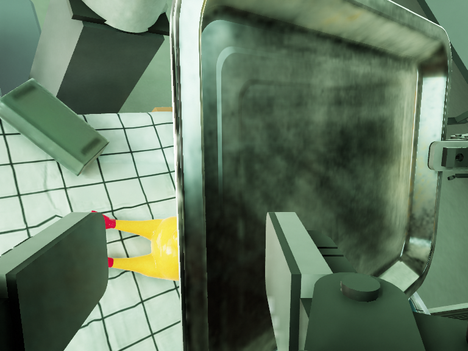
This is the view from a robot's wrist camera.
forward distance from the gripper tips along the approach axis to point (186, 227): 0.015 m
point (295, 3) horizontal offset from tool tip: right 0.036 m
distance from fingertips to point (326, 70): 0.129 m
Wrist-cam up/down from the gripper axis toward point (295, 3): up
axial distance tip to point (295, 3): 0.066 m
